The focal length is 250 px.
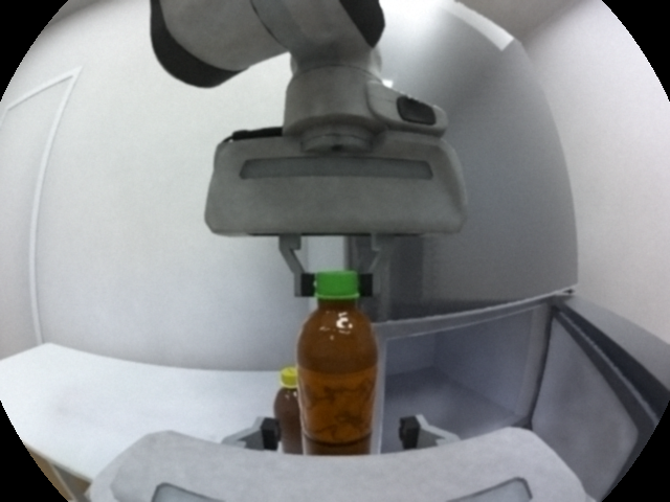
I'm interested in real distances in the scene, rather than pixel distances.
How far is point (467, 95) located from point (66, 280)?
1.40 metres

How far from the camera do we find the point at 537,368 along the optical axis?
1.445 ft

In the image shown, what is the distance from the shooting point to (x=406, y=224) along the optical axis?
17.1 centimetres

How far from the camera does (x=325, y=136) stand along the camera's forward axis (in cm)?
16.1

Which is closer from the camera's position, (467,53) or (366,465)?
(366,465)

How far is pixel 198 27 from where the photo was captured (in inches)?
4.09

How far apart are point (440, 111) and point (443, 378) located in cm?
88.1

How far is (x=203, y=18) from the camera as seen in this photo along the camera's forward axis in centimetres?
9.9

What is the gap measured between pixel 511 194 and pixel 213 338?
35.69 inches

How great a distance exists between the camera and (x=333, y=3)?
9.7cm

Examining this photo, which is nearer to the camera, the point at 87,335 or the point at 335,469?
the point at 335,469

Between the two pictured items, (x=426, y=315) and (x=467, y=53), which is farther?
(x=467, y=53)

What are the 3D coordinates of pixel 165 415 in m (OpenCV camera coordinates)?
(-0.409, 0.398, 0.422)

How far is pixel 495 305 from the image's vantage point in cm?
30.2

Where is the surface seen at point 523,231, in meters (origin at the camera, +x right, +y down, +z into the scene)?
(0.296, -0.030, 0.319)

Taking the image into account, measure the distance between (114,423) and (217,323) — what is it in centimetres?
48.3

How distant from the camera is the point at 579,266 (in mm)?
1136
